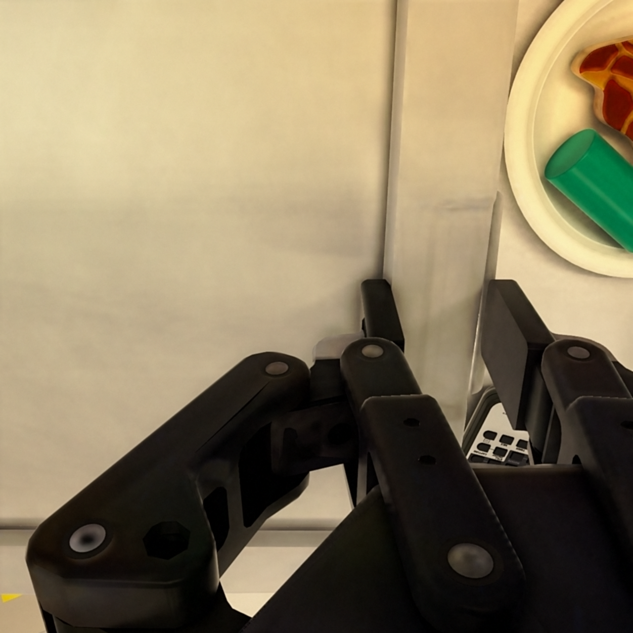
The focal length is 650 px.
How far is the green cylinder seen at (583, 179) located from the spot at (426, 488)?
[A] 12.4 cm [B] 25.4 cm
B
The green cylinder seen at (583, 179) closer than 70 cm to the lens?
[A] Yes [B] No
A
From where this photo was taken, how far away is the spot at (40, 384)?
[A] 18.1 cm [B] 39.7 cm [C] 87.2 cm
A
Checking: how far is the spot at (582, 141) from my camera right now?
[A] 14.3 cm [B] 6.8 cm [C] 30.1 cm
C
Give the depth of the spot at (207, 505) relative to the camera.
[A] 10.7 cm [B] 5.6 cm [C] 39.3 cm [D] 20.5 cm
A
